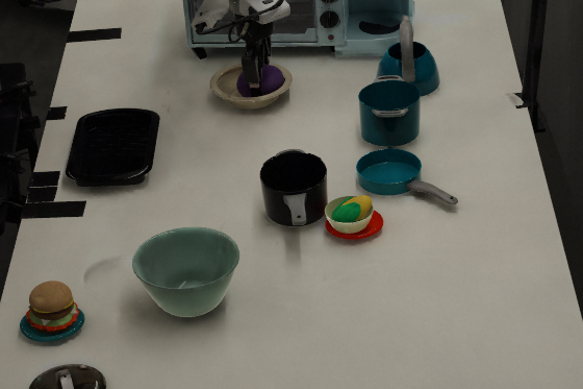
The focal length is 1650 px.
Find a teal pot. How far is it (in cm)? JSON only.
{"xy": [379, 123], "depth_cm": 296.6}
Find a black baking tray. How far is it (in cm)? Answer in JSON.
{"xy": [107, 149], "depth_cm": 303.2}
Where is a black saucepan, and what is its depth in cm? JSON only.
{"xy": [281, 183], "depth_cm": 285.0}
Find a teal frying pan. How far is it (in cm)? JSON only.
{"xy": [400, 173], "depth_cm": 291.1}
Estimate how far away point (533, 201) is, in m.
2.815
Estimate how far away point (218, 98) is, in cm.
318.4
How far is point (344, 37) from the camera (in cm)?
327.5
